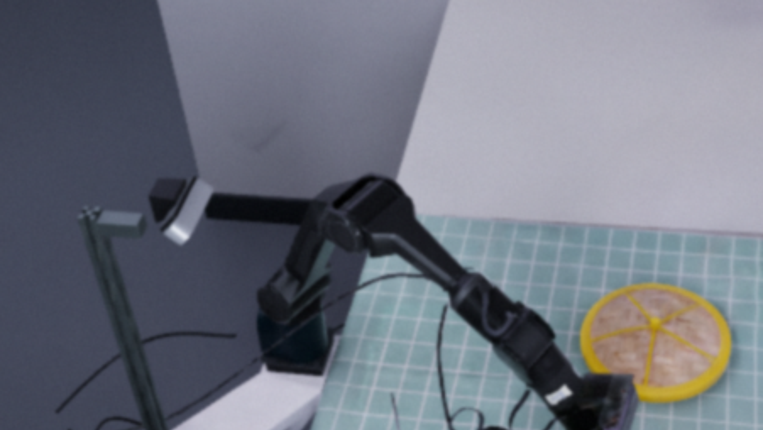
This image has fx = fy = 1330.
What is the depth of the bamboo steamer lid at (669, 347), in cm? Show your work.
Actual span ≈ 21.8 cm
Opposite edges: (595, 304), (719, 377)
Span in the image = √((719 - 595)² + (377 - 304)²) = 144 px
Distance = focal length × actual span / span in the image = 1330 × 21.8 / 144 = 201.3 cm
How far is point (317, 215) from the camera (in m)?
1.707
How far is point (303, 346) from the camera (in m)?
1.921
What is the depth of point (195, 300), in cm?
313.4
